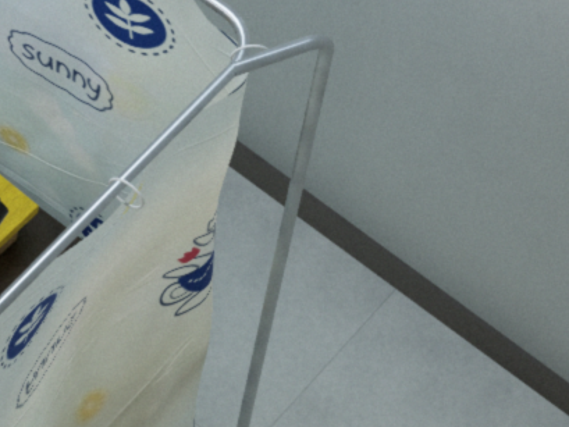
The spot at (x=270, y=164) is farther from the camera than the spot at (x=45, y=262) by 1.82 m.
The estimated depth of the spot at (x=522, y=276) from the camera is 5.22 m.
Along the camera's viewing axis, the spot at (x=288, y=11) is 5.12 m out.
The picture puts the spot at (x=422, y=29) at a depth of 4.90 m.
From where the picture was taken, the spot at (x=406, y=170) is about 5.22 m away.
